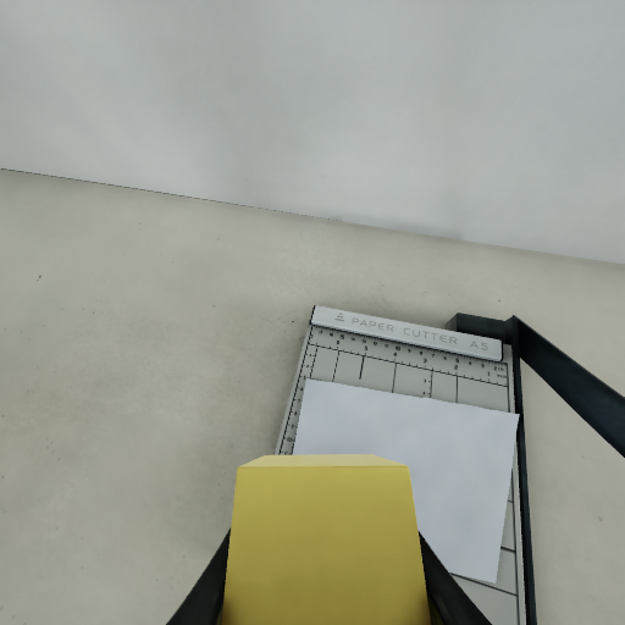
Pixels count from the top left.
What's the distance to the grey paper cutter at [352, 343] from the camera position? Answer: Approx. 236mm
Please compare the black cutter handle at [592, 408] and the spot at [44, 231] and say which is nearer to the camera. Answer: The black cutter handle at [592, 408]
Please report the distance between the lens and the spot at [50, 520]. Answer: Approx. 230mm
How far from the camera would you say the spot at [219, 326] is? Answer: Approx. 290mm
